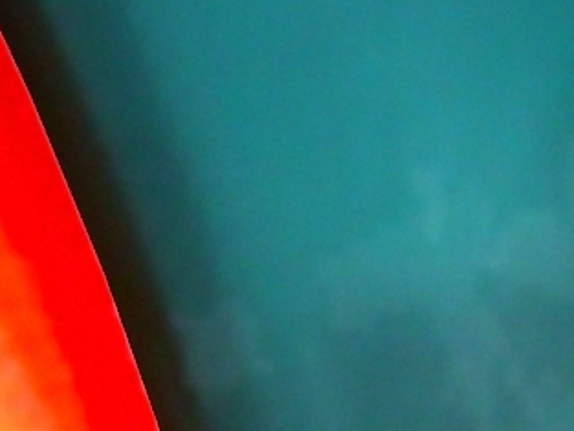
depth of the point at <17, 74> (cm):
10.6
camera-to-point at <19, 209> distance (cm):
10.4
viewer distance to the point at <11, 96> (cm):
10.3
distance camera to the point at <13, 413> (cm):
11.2
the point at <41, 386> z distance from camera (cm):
11.1
